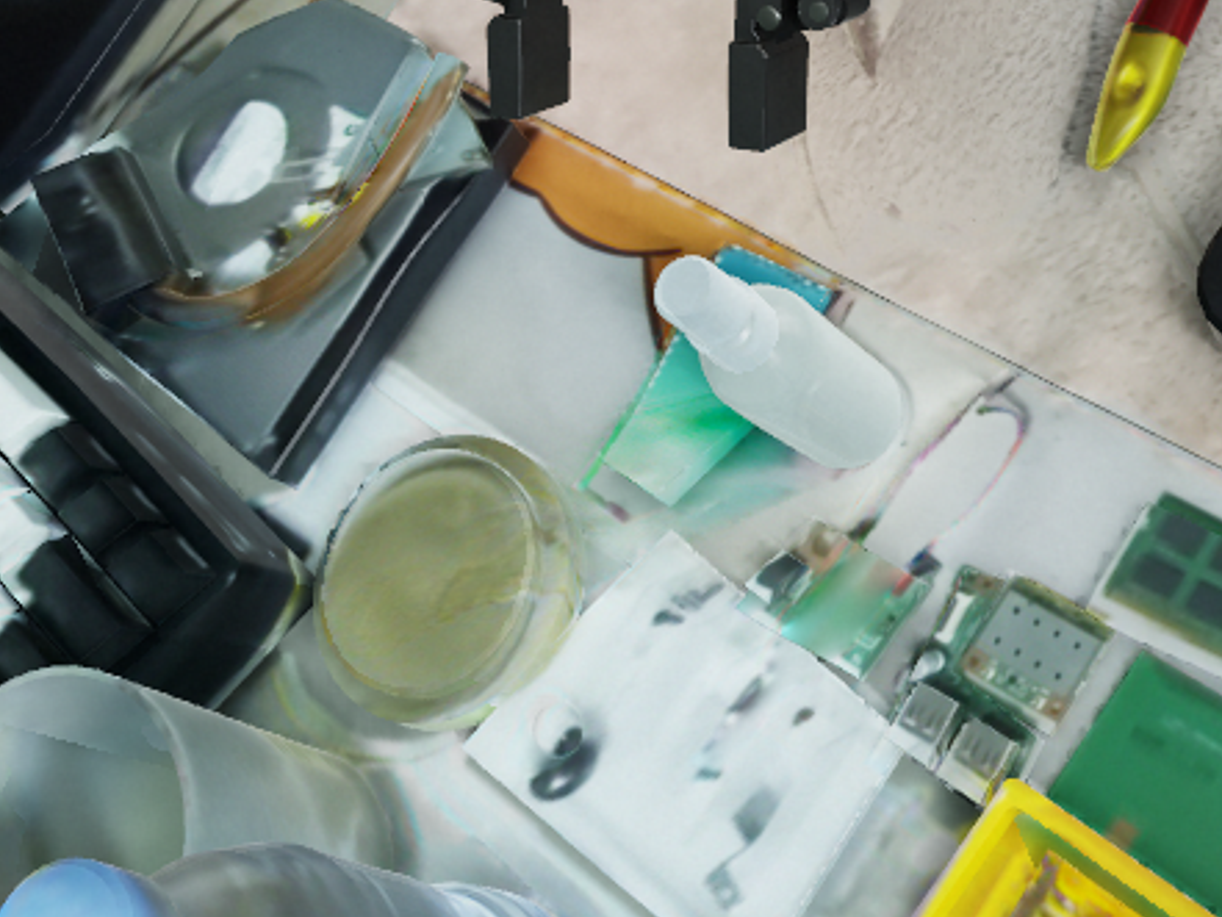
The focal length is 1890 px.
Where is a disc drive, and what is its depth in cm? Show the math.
Position in the image: (264, 256)
Opposite edges: (135, 367), (411, 33)
Span in pixels = √((411 - 135)² + (367 - 33)²) = 433 px
Real span ≈ 13.8 cm
Distance from the camera = focal length · real span / span in pixels = 1890 · 13.8 / 433 = 60.2 cm
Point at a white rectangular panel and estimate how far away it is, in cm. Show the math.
Position in the image: (635, 766)
Opposite edges: (602, 872), (800, 645)
Span in pixels = √((800 - 602)² + (872 - 645)²) = 301 px
Real span ≈ 7.8 cm
Distance from the camera = focal length · real span / span in pixels = 1890 · 7.8 / 301 = 49.0 cm
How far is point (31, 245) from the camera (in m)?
0.650
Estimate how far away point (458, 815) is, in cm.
52.2
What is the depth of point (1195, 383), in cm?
48.2
